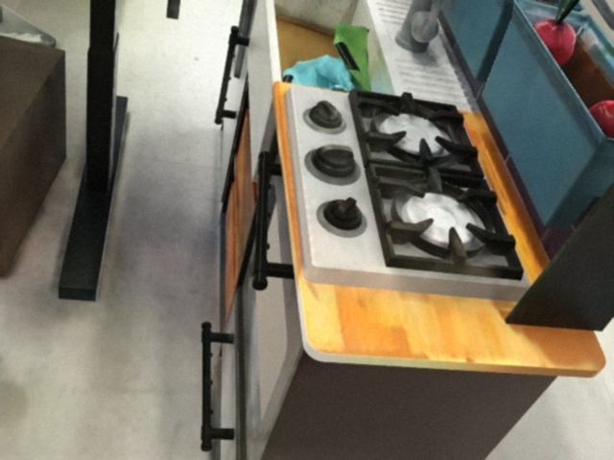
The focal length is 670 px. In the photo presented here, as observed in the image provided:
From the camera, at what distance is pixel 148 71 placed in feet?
5.868

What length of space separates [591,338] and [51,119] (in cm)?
105.9

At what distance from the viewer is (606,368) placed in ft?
4.617

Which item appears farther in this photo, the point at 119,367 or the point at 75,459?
the point at 119,367

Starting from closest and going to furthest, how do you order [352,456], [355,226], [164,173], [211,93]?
[355,226]
[352,456]
[164,173]
[211,93]

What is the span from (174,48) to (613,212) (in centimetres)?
159.0

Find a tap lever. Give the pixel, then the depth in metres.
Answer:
(420, 33), 0.913 metres

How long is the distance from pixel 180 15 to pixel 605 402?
1.567 m

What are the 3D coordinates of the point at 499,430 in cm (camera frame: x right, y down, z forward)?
(21.5, 22.5, 75.0)

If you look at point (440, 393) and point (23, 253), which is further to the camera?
point (23, 253)

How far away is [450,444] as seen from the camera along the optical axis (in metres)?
0.763

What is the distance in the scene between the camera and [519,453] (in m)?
1.204

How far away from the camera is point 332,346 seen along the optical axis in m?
0.553

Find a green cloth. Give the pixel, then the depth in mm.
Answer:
[351,48], 928 mm

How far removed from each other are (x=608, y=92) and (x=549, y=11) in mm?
125

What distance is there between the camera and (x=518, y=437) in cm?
122.9

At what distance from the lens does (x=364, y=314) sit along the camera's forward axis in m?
0.585

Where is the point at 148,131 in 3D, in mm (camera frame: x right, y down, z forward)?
(-381, -236, 1607)

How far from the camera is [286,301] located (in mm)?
727

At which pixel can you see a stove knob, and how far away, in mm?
(322, 159), 686 mm
